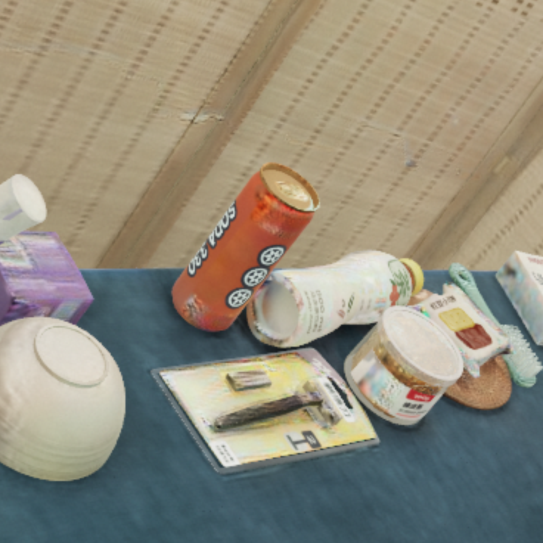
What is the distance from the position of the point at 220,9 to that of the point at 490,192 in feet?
2.058

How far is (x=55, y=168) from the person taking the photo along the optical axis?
175.6cm

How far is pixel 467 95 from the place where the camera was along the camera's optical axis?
1930 millimetres

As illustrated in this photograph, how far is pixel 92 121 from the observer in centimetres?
171.9

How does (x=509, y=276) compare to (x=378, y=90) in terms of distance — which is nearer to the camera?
(x=509, y=276)

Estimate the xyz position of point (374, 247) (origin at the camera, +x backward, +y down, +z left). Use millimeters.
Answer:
(-2108, -40, -168)

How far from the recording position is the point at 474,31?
1842 mm

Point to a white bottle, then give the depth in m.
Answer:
(317, 291), 1.082 m

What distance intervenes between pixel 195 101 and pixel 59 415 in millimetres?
986

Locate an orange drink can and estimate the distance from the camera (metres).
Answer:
[258, 219], 0.992 metres

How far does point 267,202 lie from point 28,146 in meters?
0.799

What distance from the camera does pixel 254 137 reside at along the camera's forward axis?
1.853 metres

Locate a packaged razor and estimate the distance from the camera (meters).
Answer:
(267,402), 1.001 meters

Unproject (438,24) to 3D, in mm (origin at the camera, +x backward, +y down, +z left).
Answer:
(-1808, -351, -237)

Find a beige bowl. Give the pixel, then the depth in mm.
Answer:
(45, 377), 833 mm

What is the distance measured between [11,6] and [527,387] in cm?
75.6

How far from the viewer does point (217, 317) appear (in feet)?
3.435

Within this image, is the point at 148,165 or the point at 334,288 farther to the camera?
the point at 148,165

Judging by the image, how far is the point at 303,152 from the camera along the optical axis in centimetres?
190.5

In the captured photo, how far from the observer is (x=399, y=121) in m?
1.921

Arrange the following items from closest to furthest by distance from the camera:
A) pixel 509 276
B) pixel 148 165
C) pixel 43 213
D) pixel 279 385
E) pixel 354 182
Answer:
pixel 43 213
pixel 279 385
pixel 509 276
pixel 148 165
pixel 354 182
